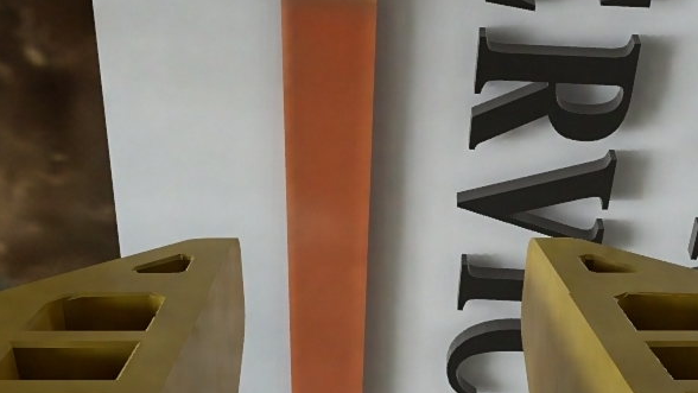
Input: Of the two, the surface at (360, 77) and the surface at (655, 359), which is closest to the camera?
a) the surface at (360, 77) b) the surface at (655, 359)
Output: b
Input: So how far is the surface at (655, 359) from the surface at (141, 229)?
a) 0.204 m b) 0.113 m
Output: b
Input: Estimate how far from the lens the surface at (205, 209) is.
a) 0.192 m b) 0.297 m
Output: a
